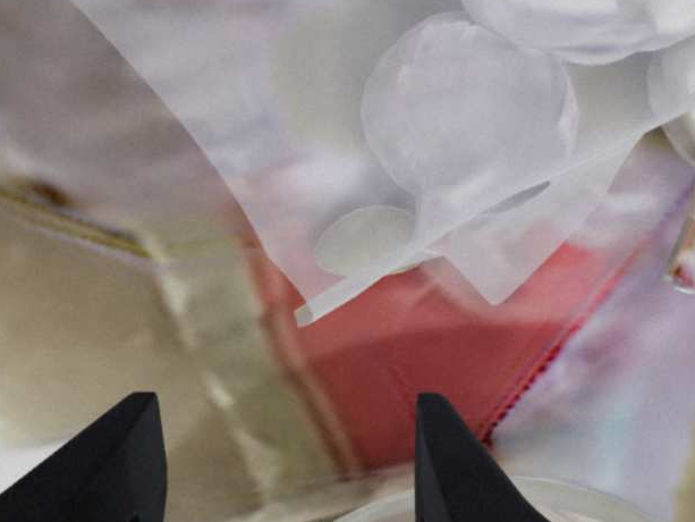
Is point (476, 479) nearer than 62 mm to the camera or not? True or false?
False
Is point (691, 488) nearer than 100 mm to the camera or not? True or false?
False
Is point (140, 508) nearer than 80 mm to the camera or not? True or false?
False
Is point (626, 395) nearer than 110 mm to the camera or not? True or false?
False
Is point (396, 388) nearer than 90 mm to the camera or not? True or false?
False
Is point (659, 174) nearer than 100 mm to the camera or not? True or false?
False
Where along the depth axis is point (532, 359), counting from the camera?
223 mm.
How far from point (396, 388) is point (626, 395)?
It comes to 51 mm.
